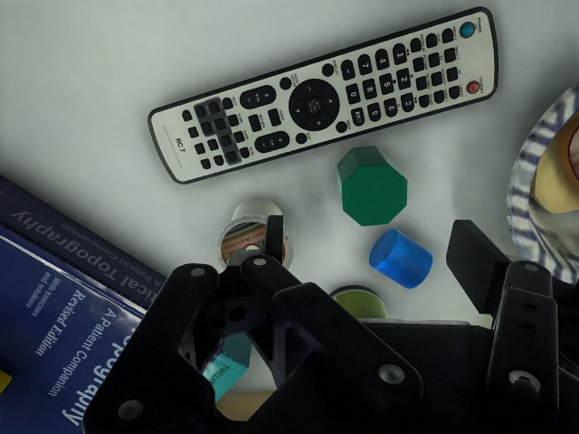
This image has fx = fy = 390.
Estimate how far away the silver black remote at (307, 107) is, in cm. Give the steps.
Physical size ≈ 20.6 cm
Opposite edges: (158, 154), (497, 48)
Apparent size = √((497 − 158)² + (154 − 48)²) = 355 px
Depth = focal length × physical size / apparent size = 390 × 20.6 / 355 = 22.6 cm
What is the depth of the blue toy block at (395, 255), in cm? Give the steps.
Physical size ≈ 4.2 cm
Opposite edges: (375, 242), (426, 276)
Apparent size = √((426 − 375)² + (276 − 242)²) = 61 px
Depth = focal length × physical size / apparent size = 390 × 4.2 / 61 = 26.9 cm
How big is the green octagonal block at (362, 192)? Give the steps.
Physical size ≈ 4.4 cm
Opposite edges: (344, 211), (393, 162)
Apparent size = √((393 − 344)² + (211 − 162)²) = 69 px
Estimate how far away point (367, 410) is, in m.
0.074
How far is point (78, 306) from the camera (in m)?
0.260
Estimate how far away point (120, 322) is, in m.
0.266
